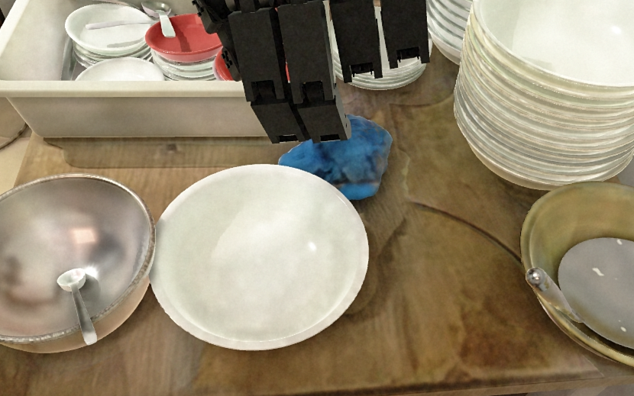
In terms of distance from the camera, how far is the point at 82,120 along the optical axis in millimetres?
552

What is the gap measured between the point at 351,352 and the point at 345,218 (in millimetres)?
109

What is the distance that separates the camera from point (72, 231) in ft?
1.56

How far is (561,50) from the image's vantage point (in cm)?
50.9

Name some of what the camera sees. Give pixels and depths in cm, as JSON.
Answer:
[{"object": "teaspoon", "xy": [72, 278], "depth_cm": 46.1}, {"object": "flat grey scoop", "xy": [624, 291], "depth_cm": 46.8}, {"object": "white bowl", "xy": [293, 257], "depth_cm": 48.9}]

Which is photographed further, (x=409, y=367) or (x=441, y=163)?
(x=441, y=163)

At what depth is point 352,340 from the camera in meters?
0.45

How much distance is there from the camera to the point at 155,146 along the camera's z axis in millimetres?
580

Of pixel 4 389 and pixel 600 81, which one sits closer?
pixel 4 389

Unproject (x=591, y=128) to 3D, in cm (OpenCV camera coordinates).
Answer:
(21.8, -5.5, 43.6)

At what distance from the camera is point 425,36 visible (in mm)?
328

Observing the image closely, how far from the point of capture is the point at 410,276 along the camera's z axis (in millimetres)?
492

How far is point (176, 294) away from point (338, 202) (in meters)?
0.15

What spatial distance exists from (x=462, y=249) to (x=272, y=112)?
24.5 cm

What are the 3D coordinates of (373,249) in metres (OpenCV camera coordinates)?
(0.052, 0.048, 0.508)

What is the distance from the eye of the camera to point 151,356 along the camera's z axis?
1.442ft

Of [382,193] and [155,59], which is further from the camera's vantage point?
[155,59]

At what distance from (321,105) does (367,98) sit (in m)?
0.30
